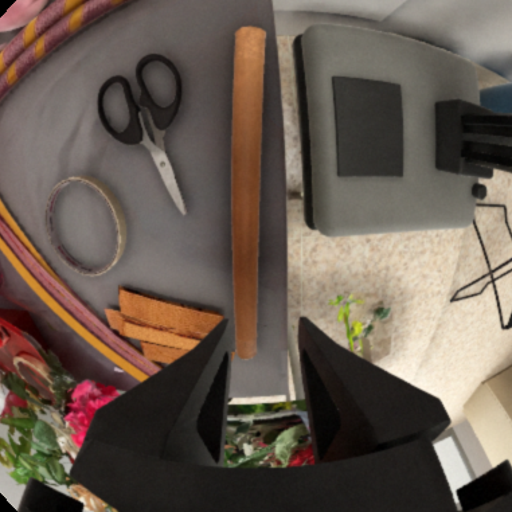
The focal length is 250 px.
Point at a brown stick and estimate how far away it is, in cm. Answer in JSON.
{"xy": [246, 299], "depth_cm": 17.2}
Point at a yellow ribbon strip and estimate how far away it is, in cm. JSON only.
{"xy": [4, 247], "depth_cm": 15.3}
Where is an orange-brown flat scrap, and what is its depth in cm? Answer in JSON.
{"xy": [191, 320], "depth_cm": 18.9}
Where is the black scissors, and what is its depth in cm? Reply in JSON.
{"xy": [165, 116], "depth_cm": 12.7}
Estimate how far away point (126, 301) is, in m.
0.180
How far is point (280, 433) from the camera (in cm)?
29.8
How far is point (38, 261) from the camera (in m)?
0.166
